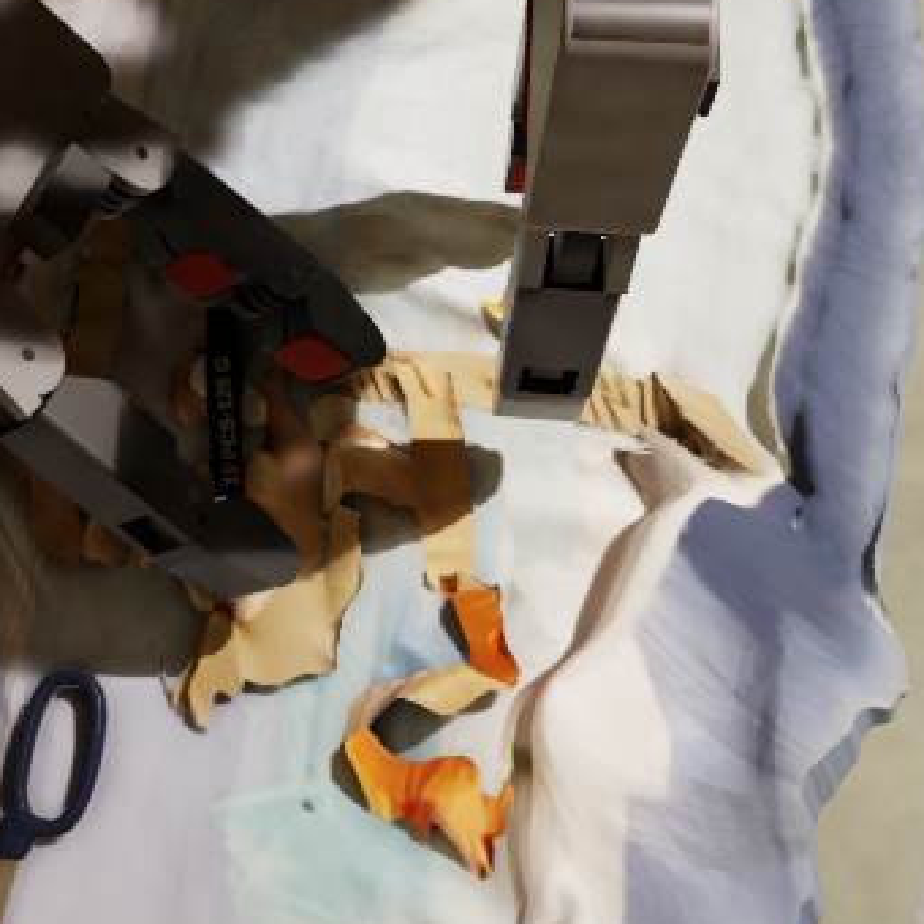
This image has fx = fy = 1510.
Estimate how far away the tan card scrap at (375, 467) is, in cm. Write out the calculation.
Actual size: about 4.6 cm
Opposite edges: (320, 469), (412, 466)
Size in pixels = sqrt((412 - 320)^2 + (469 - 466)^2) = 92 px
Distance from the camera = focal length * actual size / size in pixels = 1510 * 4.6 / 92 = 75.5 cm
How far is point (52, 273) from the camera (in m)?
0.816
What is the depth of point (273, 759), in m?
0.721
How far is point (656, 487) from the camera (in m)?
0.739
